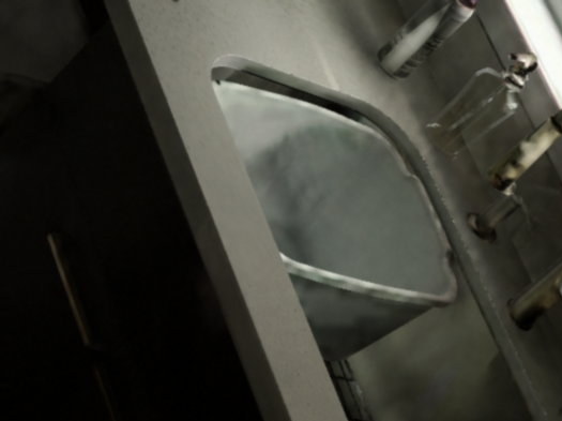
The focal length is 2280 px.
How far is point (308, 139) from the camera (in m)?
3.098
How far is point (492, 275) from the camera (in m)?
3.057
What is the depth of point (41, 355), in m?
2.858
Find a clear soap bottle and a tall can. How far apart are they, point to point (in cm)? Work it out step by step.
Clear soap bottle: at (482, 109), depth ≈ 312.8 cm
Tall can: at (414, 47), depth ≈ 319.3 cm
Offset in the image plane ≈ 12.8 cm
Depth offset = 319.3 - 312.8 = 6.5 cm
Distance = sqrt(offset in the image plane^2 + depth offset^2) = sqrt(12.8^2 + 6.5^2) = 14.4 cm
